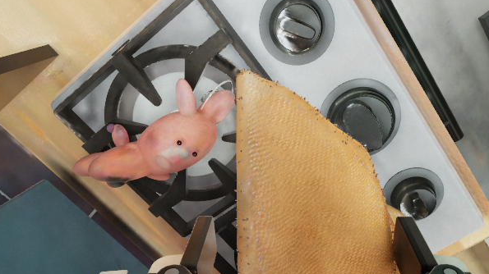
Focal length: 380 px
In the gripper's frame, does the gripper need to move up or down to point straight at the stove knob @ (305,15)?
Move the gripper up.

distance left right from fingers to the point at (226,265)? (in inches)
Probably 2.4 inches to the left.

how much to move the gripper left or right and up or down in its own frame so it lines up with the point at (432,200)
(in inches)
The gripper should go 4.1 inches to the right and 1.6 inches down.

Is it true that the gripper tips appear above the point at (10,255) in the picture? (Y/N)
Y.

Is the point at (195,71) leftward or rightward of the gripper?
The point at (195,71)? left.

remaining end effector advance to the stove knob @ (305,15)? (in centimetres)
Roughly 9.1 centimetres.

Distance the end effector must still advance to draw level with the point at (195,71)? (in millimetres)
I'd say 88 millimetres.

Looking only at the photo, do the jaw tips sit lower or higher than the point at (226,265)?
The jaw tips are higher in the photo.

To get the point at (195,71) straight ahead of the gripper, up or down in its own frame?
In the gripper's frame, the vertical direction toward the point at (195,71) is up.

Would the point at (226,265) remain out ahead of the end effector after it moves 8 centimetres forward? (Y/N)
Y

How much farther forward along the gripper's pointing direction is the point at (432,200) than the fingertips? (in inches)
3.6 inches forward.

